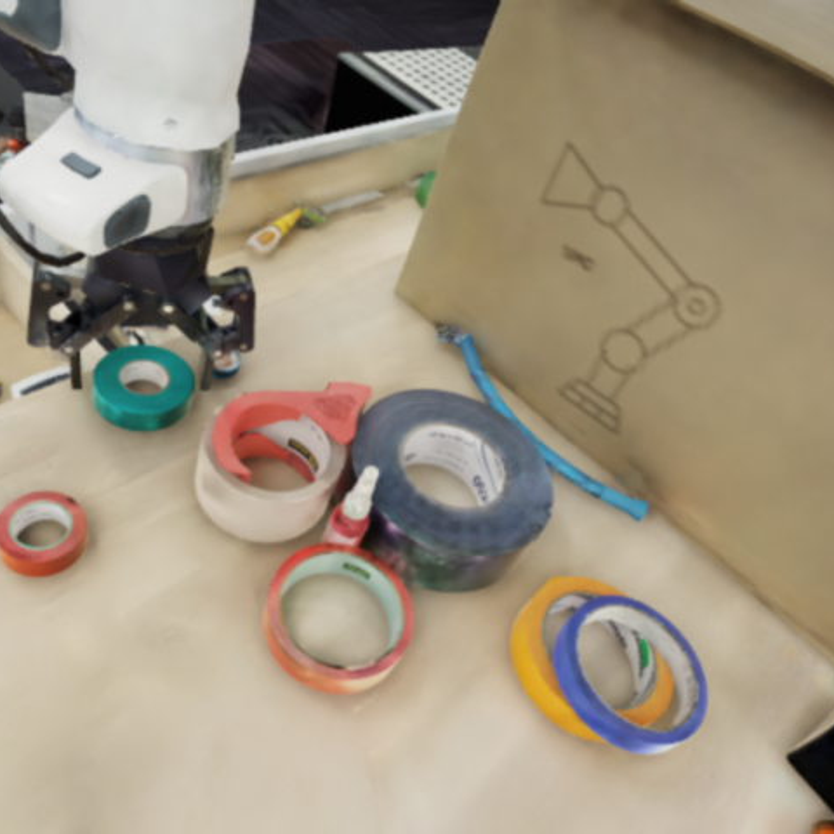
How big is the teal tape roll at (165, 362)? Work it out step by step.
True size ≈ 7.3 cm
Opposite edges: (92, 387), (194, 387)
Size in pixels = 194 − 92 = 102 px
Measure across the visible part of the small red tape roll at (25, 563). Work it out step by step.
True size ≈ 5.3 cm
Opposite edges: (40, 492), (40, 576)
Size in pixels = 576 − 492 = 84 px
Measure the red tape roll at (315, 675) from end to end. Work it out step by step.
True size ≈ 9.2 cm
Opposite edges: (273, 576), (399, 660)
Size in pixels = √((399 − 273)² + (660 − 576)²) = 151 px
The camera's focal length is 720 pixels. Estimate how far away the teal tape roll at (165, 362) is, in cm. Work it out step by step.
Distance from the camera = focal length × true size / size in pixels = 720 × 7.3 / 102 = 51.5 cm
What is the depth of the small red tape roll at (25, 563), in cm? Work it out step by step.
Distance from the camera = focal length × true size / size in pixels = 720 × 5.3 / 84 = 45.4 cm
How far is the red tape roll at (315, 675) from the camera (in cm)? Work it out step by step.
Distance from the camera = focal length × true size / size in pixels = 720 × 9.2 / 151 = 43.9 cm
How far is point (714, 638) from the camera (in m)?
0.533
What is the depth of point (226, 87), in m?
0.371
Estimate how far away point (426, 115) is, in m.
1.155
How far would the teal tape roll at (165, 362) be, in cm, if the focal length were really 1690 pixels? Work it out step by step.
Distance from the camera = focal length × true size / size in pixels = 1690 × 7.3 / 102 = 121.0 cm
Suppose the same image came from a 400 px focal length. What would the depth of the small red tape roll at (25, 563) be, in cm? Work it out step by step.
Distance from the camera = focal length × true size / size in pixels = 400 × 5.3 / 84 = 25.2 cm
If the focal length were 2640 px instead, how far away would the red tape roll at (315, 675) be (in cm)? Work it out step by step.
Distance from the camera = focal length × true size / size in pixels = 2640 × 9.2 / 151 = 160.8 cm
